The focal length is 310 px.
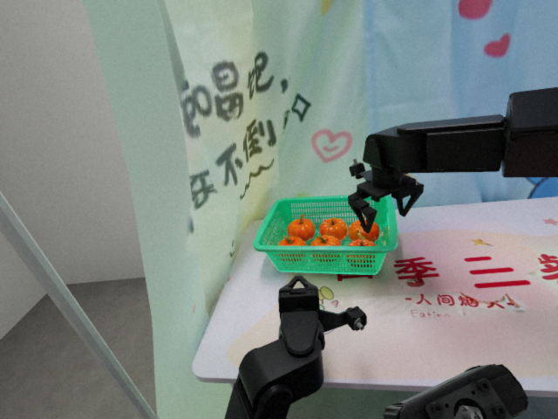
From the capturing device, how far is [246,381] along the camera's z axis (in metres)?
0.40

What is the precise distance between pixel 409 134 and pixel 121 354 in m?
1.76

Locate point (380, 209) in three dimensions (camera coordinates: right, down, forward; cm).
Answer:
(29.5, 0.1, 89.1)

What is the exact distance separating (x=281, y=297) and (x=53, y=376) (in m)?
1.74

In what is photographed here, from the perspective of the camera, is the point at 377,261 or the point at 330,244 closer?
the point at 377,261

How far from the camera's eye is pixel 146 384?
1439 millimetres

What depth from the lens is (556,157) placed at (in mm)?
410

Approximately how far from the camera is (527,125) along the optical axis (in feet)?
1.30

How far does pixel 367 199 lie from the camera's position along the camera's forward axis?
0.90 metres

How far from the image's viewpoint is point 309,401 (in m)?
1.24

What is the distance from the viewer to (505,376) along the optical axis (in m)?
0.21

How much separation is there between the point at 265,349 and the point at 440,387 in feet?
0.84

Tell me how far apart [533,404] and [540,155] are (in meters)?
1.16

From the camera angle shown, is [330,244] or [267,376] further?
[330,244]

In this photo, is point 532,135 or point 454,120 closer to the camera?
point 532,135

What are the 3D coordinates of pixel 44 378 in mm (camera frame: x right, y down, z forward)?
(-1206, 866, 1576)

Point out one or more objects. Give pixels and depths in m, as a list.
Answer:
- green plastic basket (383, 207): 0.882 m
- orange pumpkin (308, 230): 0.900 m

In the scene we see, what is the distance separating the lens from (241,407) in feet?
1.31
